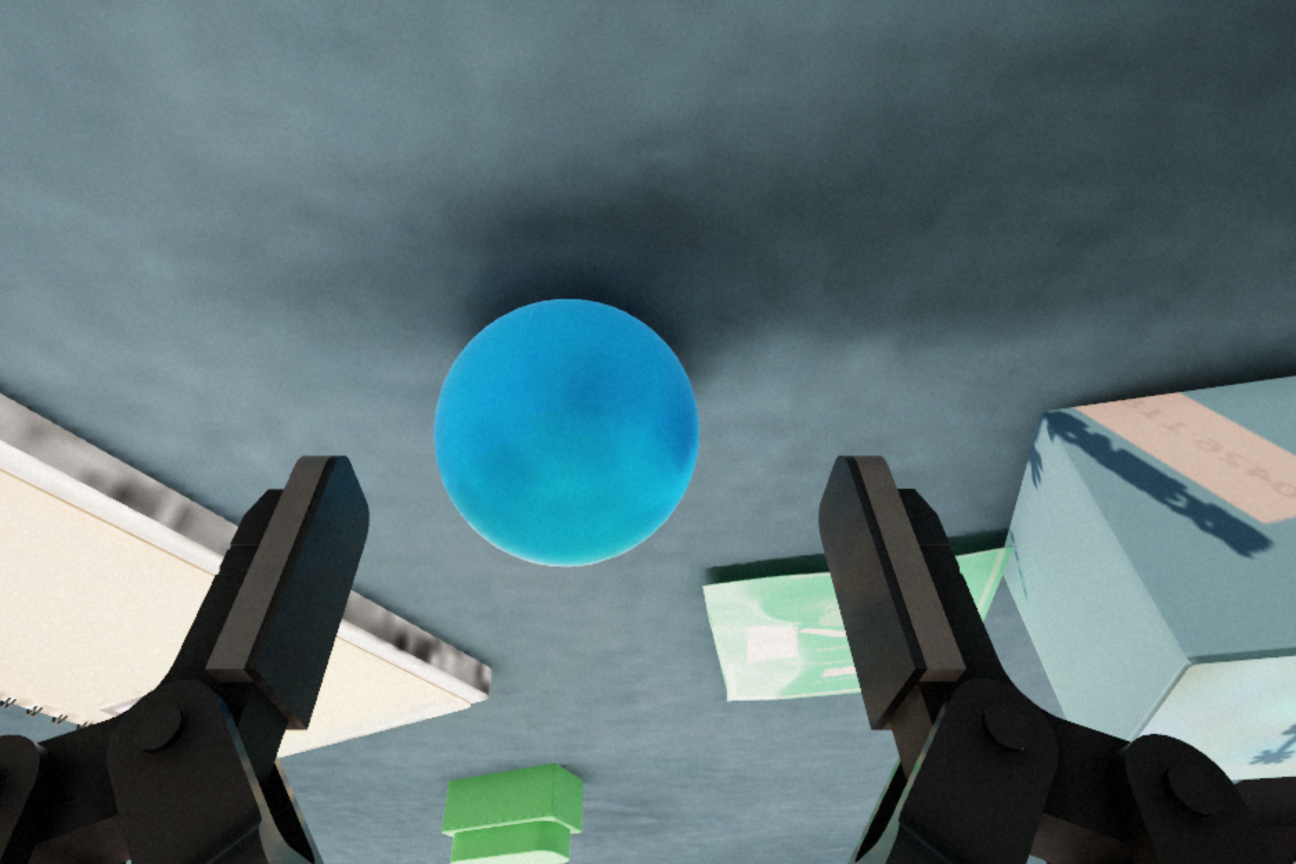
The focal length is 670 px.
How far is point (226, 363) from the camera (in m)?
0.152
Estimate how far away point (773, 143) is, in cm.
11.8
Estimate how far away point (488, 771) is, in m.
0.344
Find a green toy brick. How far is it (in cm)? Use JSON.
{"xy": [507, 802], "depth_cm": 33.2}
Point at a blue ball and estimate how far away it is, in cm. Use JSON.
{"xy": [590, 421], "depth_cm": 10.6}
